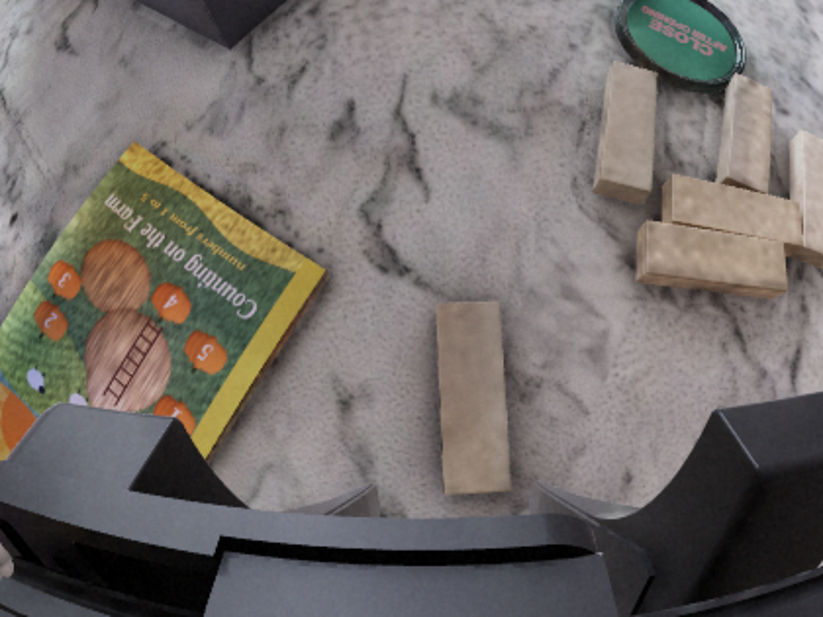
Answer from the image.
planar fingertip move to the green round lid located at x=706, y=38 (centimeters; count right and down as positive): (15.9, -13.2)
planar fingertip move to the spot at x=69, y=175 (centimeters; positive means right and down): (-22.0, -7.0)
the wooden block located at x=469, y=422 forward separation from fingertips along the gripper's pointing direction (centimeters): 4.4
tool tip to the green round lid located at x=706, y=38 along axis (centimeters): 20.2
